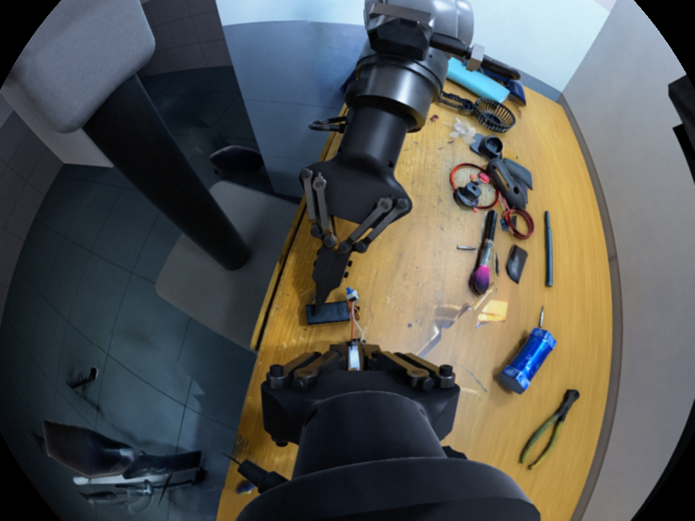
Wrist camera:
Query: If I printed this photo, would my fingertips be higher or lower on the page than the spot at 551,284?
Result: Lower
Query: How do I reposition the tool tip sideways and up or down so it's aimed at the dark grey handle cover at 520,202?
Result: Right by 23 cm and up by 15 cm
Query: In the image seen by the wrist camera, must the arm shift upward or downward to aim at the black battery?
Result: Up
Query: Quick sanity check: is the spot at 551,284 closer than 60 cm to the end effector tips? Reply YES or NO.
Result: YES
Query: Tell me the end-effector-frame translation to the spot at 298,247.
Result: Left by 6 cm, up by 9 cm and forward by 6 cm
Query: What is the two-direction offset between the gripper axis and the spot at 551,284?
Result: Right by 25 cm and up by 4 cm
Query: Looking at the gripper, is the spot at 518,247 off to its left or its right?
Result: Right
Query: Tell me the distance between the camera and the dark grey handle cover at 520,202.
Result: Approx. 30 cm
